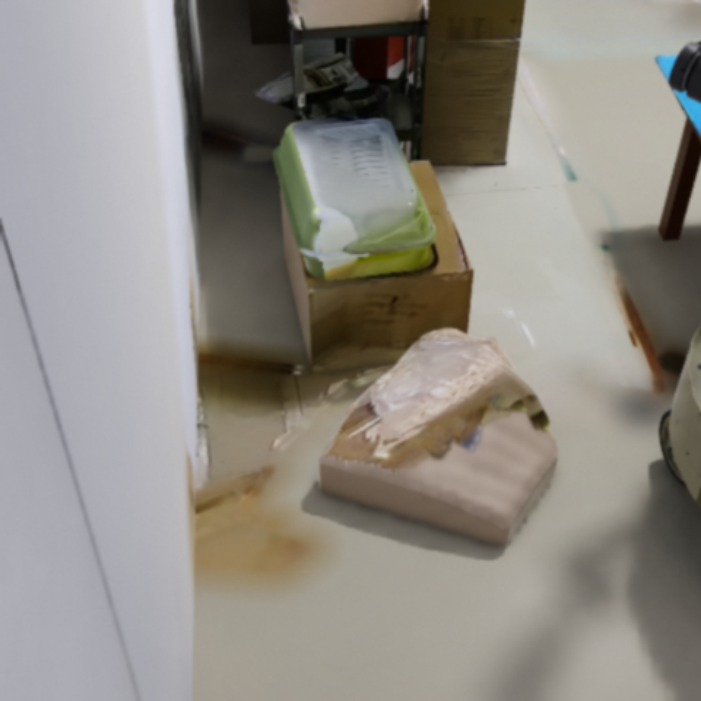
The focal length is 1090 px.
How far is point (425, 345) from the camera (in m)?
2.095
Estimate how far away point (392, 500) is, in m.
1.975
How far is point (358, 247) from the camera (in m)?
2.043
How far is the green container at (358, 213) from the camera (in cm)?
209.7
